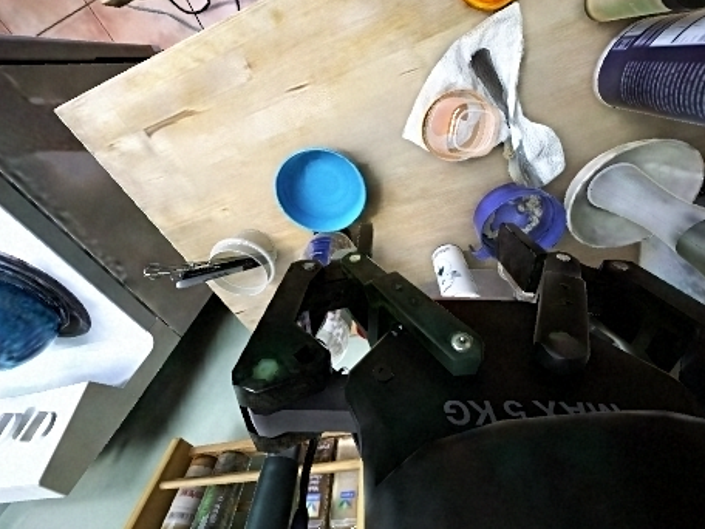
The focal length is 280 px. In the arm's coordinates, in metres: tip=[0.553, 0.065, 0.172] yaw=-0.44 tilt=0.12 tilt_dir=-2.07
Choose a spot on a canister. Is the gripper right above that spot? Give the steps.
Canister: pixel (701, 75)
Spot straight below the gripper: (403, 139)
Error right in the image ≈ 0.208 m
Error up in the image ≈ 0.076 m
Image right, in the arm's axes = (cos(yaw), sin(yaw)) = (cos(-0.44), sin(-0.44)) = (0.905, -0.426)
Image up, in the arm's axes = (-sin(yaw), cos(yaw)) = (0.426, 0.905)
Move = error right * image right + error up * image up = 0.208 * (0.905, -0.426) + 0.076 * (0.426, 0.905) = (0.221, -0.020) m
Target = tip + move = (0.553, 0.065) + (0.221, -0.020) = (0.774, 0.045) m
Length of the move = sqrt(0.221^2 + (-0.020)^2) = 0.222 m
Lined up (within 0.02 m)? 0.222 >= 0.02, so no
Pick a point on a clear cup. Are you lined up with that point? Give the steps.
Clear cup: pixel (463, 127)
Spot straight below the gripper: (403, 139)
Error right in the image ≈ 0.048 m
Error up in the image ≈ 0.032 m
Image right, in the arm's axes = (cos(yaw), sin(yaw)) = (cos(-0.44), sin(-0.44)) = (0.905, -0.426)
Image up, in the arm's axes = (-sin(yaw), cos(yaw)) = (0.426, 0.905)
Move = error right * image right + error up * image up = 0.048 * (0.905, -0.426) + 0.032 * (0.426, 0.905) = (0.057, 0.009) m
Target = tip + move = (0.553, 0.065) + (0.057, 0.009) = (0.610, 0.074) m
Length of the move = sqrt(0.057^2 + 0.009^2) = 0.058 m
Lined up (within 0.02 m)? 0.058 >= 0.02, so no
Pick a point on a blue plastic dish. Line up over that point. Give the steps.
Blue plastic dish: pixel (309, 183)
Spot straight below the gripper: (403, 139)
Error right in the image ≈ -0.126 m
Error up in the image ≈ -0.058 m
Image right, in the arm's axes = (cos(yaw), sin(yaw)) = (cos(-0.44), sin(-0.44)) = (0.905, -0.426)
Image up, in the arm's axes = (-sin(yaw), cos(yaw)) = (0.426, 0.905)
Move = error right * image right + error up * image up = -0.126 * (0.905, -0.426) + (-0.058) * (0.426, 0.905) = (-0.139, 0.001) m
Target = tip + move = (0.553, 0.065) + (-0.139, 0.001) = (0.414, 0.066) m
Length of the move = sqrt((-0.139)^2 + 0.001^2) = 0.139 m
Lined up already (within 0.02 m)? 0.139 >= 0.02, so no
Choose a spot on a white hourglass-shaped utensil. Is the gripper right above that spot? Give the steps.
White hourglass-shaped utensil: pixel (630, 197)
Spot straight below the gripper: (403, 139)
Error right in the image ≈ 0.257 m
Error up in the image ≈ -0.050 m
Image right, in the arm's axes = (cos(yaw), sin(yaw)) = (cos(-0.44), sin(-0.44)) = (0.905, -0.426)
Image up, in the arm's axes = (-sin(yaw), cos(yaw)) = (0.426, 0.905)
Move = error right * image right + error up * image up = 0.257 * (0.905, -0.426) + (-0.050) * (0.426, 0.905) = (0.211, -0.155) m
Target = tip + move = (0.553, 0.065) + (0.211, -0.155) = (0.764, -0.090) m
Length of the move = sqrt(0.211^2 + (-0.155)^2) = 0.262 m
Lined up (within 0.02 m)? 0.262 >= 0.02, so no
